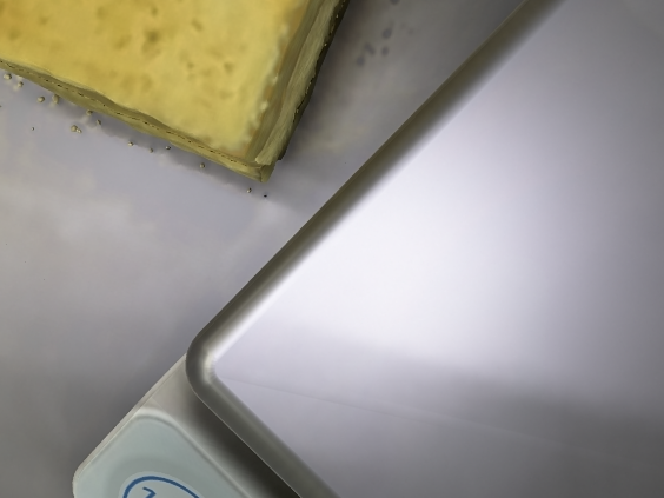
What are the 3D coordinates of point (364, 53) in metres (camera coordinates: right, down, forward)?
(0.015, -0.091, 0.384)

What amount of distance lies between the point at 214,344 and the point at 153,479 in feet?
0.26

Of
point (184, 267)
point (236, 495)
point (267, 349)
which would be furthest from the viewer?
point (184, 267)

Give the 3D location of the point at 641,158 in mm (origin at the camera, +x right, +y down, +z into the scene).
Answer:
(102, -30, 272)

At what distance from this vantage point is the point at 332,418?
0.875ft

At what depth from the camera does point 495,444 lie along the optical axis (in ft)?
0.88

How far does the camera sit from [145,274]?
37.8cm

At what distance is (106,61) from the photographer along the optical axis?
0.25m

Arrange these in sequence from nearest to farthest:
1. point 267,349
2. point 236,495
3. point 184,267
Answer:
point 267,349
point 236,495
point 184,267

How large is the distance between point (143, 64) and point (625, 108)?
0.511 feet

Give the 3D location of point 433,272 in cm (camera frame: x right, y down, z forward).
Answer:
(3.3, 0.8, 26.9)

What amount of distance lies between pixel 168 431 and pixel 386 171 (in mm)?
123

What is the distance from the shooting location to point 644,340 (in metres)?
0.27

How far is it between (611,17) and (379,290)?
118 mm

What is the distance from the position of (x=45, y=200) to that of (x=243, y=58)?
172 mm

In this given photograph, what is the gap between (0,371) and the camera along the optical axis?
0.38 metres

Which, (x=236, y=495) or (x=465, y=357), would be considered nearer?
(x=465, y=357)

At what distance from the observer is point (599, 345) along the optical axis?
10.63 inches

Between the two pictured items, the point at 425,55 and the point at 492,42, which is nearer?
the point at 492,42

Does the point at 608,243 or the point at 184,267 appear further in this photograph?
the point at 184,267

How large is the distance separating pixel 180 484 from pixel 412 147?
0.496ft

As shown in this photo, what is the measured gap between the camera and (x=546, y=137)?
0.27 m

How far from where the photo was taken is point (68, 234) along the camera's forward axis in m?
0.38
